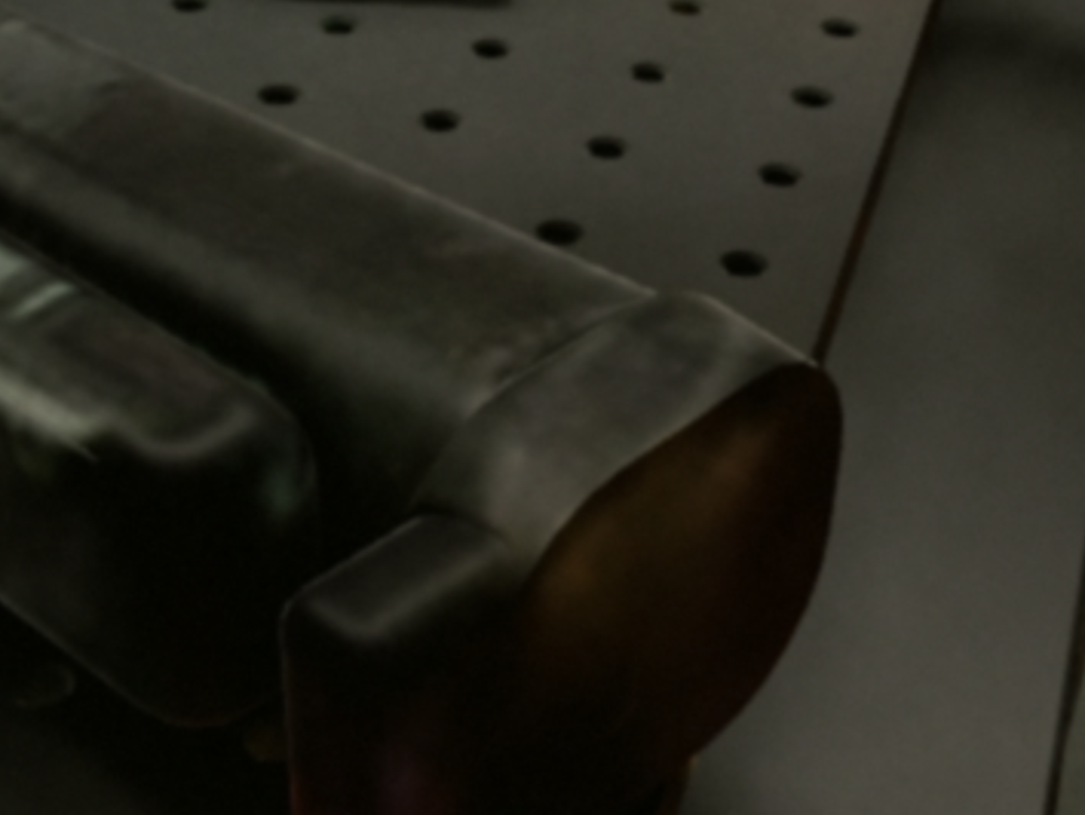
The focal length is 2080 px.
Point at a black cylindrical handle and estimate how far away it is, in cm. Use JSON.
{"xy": [577, 448], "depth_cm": 16.3}
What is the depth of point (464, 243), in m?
0.190
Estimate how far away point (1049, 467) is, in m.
0.263
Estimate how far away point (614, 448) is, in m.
0.163
